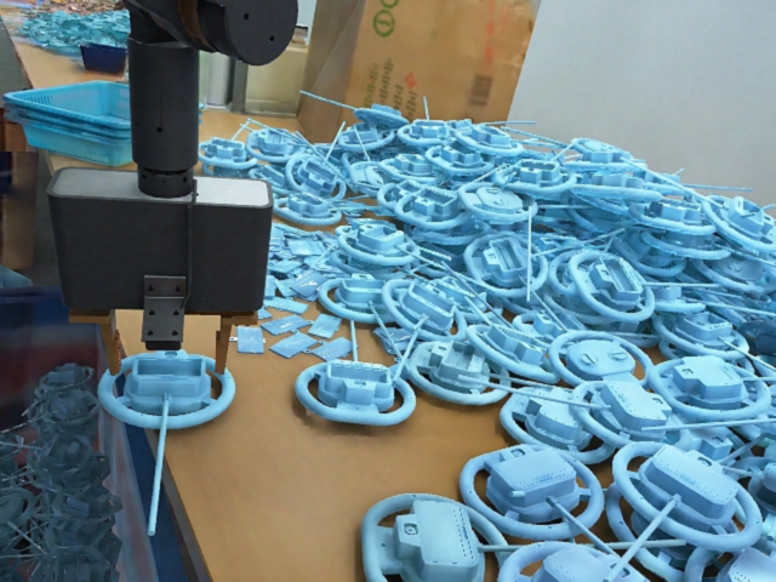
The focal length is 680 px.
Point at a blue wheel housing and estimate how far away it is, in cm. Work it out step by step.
Location: (554, 492)
Endpoints: (459, 477), (603, 507)
Span in the image = √((603 − 459)² + (507 − 477)²) = 147 px
Actual span ≈ 10.5 cm
Distance from the camera = focal length × actual span ÷ span in the image = 680 × 10.5 ÷ 147 = 48.6 cm
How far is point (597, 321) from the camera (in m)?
0.781
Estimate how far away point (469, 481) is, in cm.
50.8
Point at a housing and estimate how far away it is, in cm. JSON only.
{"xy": [420, 136], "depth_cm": 109.8}
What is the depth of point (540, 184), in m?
0.871
